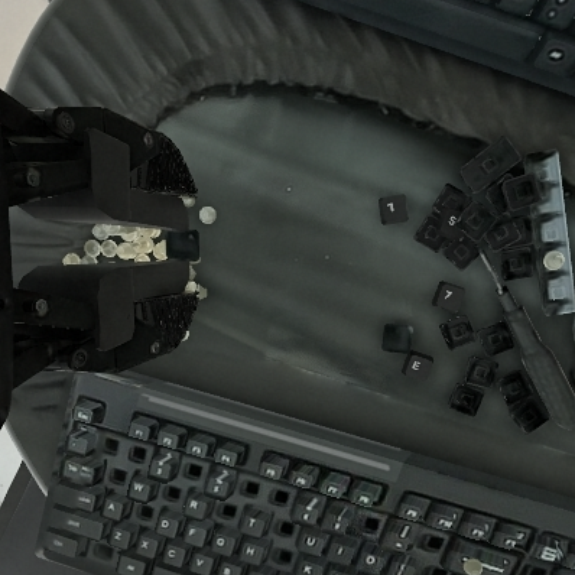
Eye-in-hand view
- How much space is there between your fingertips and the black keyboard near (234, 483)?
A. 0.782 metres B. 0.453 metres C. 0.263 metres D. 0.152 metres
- D
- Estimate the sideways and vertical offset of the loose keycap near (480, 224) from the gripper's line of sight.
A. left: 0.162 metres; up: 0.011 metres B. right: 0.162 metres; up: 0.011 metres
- B
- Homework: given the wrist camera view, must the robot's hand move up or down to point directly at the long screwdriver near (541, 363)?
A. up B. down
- B
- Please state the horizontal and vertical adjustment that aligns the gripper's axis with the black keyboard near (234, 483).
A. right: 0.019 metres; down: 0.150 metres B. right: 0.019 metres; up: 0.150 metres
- A
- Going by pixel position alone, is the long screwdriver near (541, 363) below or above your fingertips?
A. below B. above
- A
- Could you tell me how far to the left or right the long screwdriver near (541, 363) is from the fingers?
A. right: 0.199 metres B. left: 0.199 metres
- A
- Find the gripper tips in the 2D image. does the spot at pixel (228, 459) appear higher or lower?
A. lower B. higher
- A
